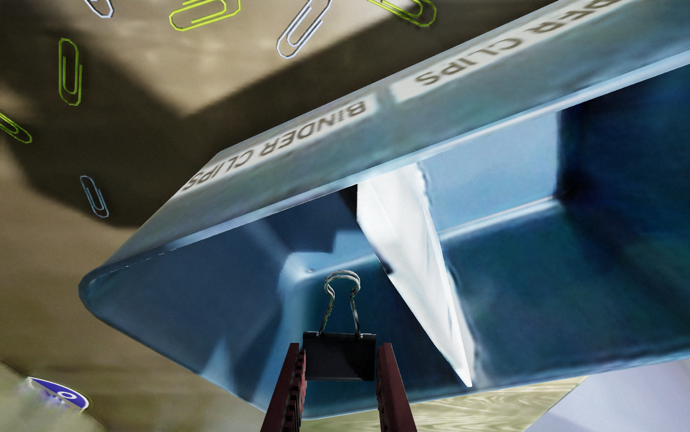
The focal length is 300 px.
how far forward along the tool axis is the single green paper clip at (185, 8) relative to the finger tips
approx. 0.028 m
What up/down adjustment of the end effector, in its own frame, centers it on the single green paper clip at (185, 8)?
up 0.149 m
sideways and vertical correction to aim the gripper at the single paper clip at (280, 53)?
left 0.027 m / up 0.134 m
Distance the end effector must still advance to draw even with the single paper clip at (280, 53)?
approx. 0.035 m
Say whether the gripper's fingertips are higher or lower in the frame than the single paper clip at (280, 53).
lower
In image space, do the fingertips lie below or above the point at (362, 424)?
above
